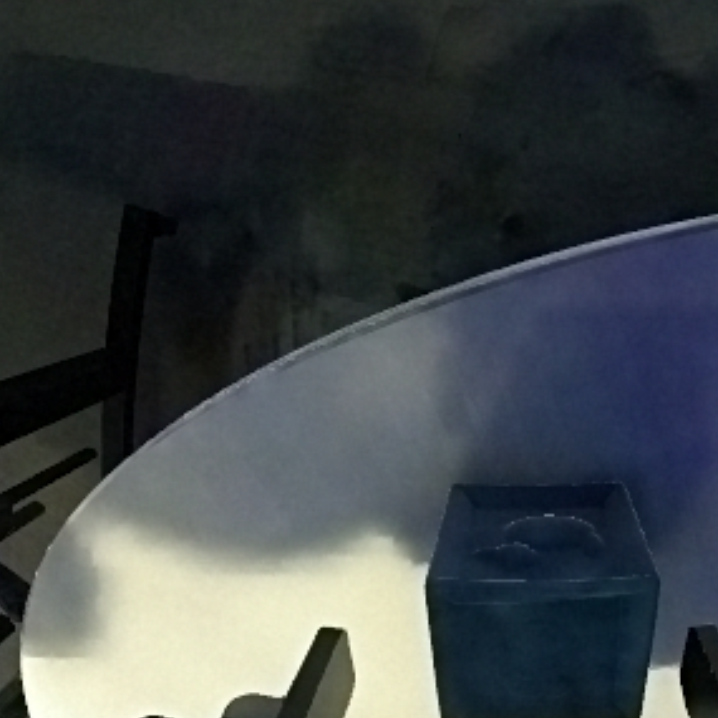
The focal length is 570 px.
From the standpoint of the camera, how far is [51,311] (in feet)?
3.857

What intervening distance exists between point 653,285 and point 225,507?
0.163m

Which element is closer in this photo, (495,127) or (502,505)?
(502,505)

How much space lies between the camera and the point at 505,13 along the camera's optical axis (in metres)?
0.763

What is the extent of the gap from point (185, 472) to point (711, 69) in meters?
0.921

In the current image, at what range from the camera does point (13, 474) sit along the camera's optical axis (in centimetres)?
136.4

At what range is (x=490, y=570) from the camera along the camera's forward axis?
13.3 centimetres

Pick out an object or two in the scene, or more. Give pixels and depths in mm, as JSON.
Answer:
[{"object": "blue building block", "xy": [502, 575], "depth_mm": 130}]

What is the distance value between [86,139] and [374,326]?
3.739ft

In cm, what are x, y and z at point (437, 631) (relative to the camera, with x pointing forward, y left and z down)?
(12.8, -1.5, 6.6)

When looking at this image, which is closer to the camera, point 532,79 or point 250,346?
point 532,79

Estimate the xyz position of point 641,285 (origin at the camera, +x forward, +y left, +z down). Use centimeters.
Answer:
(14.5, -7.9, -1.9)

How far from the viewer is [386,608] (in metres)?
0.196

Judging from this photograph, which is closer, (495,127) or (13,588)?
(13,588)

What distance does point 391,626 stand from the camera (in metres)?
0.198

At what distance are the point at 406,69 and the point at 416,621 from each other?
0.850 meters

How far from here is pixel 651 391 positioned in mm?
151

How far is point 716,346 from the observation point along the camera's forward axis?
14.2cm
